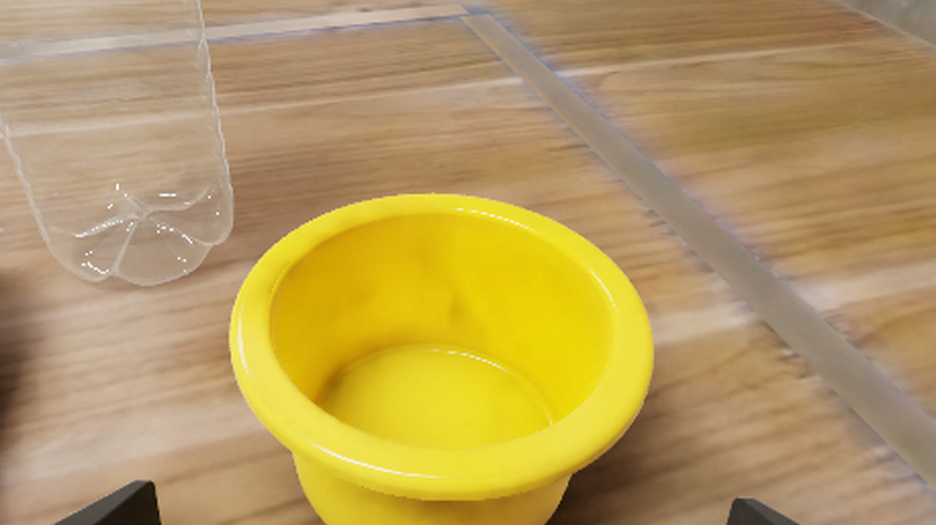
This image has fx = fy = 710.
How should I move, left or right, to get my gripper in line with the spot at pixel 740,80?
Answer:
For alignment with the spot at pixel 740,80, the direction of travel is right.
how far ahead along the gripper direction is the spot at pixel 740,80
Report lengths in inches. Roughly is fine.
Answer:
The axial distance from the jaws to the spot at pixel 740,80 is 11 inches.
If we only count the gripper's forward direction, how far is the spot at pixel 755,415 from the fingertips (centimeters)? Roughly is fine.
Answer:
Depth-wise, along the approach, the spot at pixel 755,415 lies in front of the fingers by 7 centimeters.
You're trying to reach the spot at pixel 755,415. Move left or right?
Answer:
For alignment with the spot at pixel 755,415, the direction of travel is right.
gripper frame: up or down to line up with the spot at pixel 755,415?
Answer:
To aim directly at the spot at pixel 755,415, the end effector must shift, in its own frame, down.
